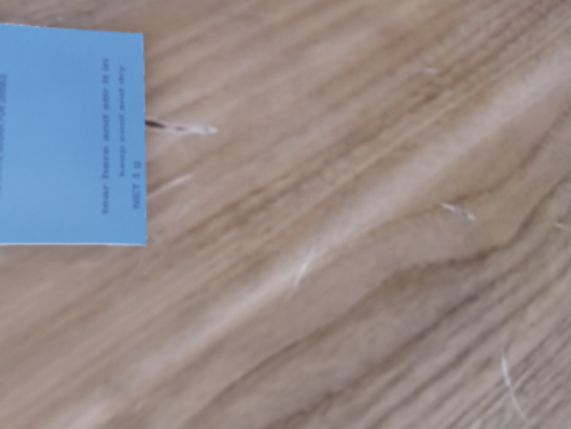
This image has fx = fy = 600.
Query: I wonder if point x=558, y=226 is further away from the camera than point x=262, y=257.
Result: yes
Query: How far does the camera sit from point x=325, y=362? Tell me briefly.
Result: The range from the camera to point x=325, y=362 is 17.9 cm.
Query: Now determine: point x=11, y=346 or point x=279, y=278, which is farther from the camera? Tell me briefly.
Result: Between point x=11, y=346 and point x=279, y=278, the greater distance from the camera belongs to point x=279, y=278.
Query: Find the depth of point x=221, y=235. Tell me briefly.
Result: Point x=221, y=235 is at a depth of 17.6 cm.
Query: How far from the camera would you say point x=347, y=156 is? Tell me briefly.
Result: The range from the camera to point x=347, y=156 is 20.0 cm.
